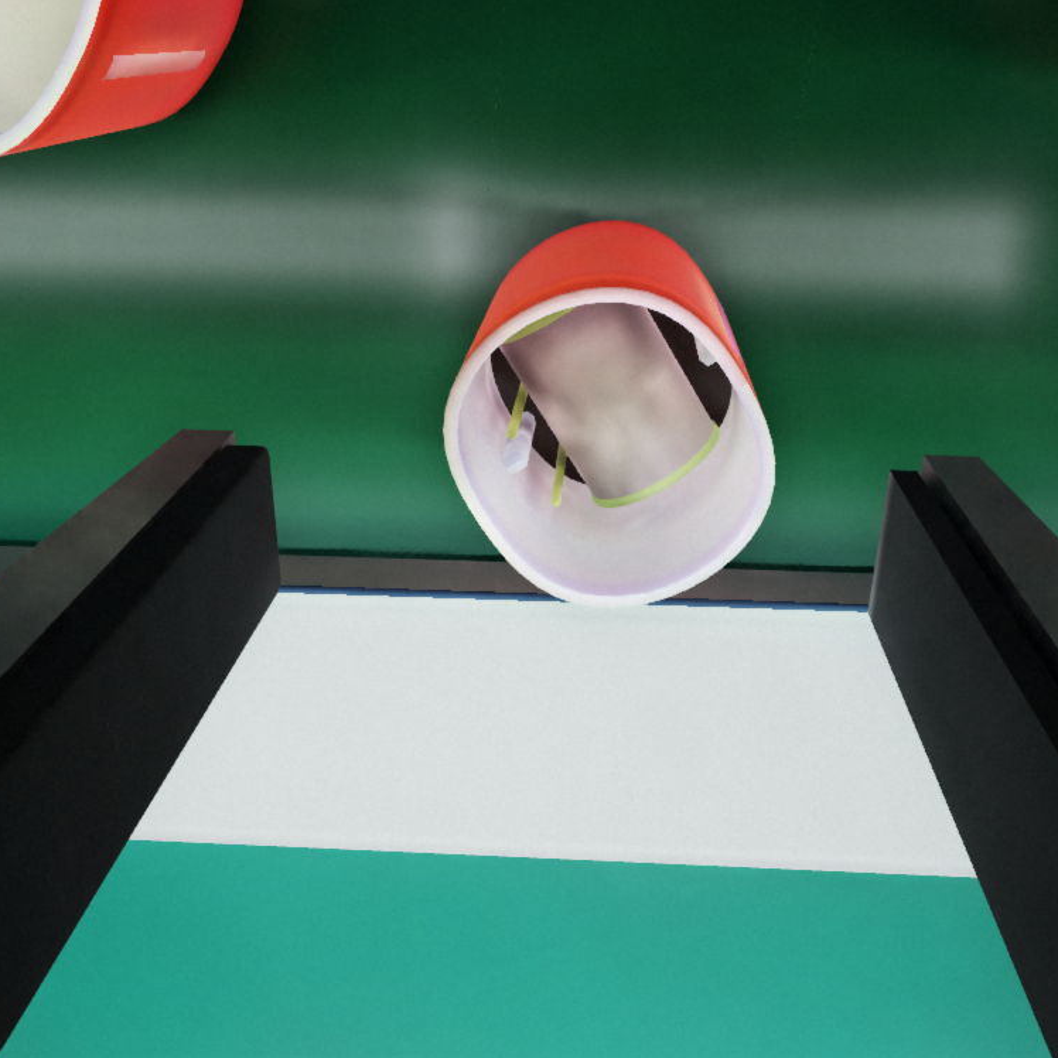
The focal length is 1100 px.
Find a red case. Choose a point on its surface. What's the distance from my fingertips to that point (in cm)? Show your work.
Where the fingertips would meet: at (571, 527), depth ≈ 8.5 cm
Red case: at (594, 463), depth ≈ 11.6 cm
Forward = object depth - fingertip depth = 11.6 - 8.5 = 3.1 cm
Right of the fingertips ≈ 0.3 cm
Down from the fingertips ≈ -0.7 cm
Distance = √(forward² + right² + down²) = √(3.1² + 0.3² + (-0.7)²) = 3.2 cm
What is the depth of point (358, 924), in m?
0.16
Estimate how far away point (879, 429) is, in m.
0.13
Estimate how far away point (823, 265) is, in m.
0.12
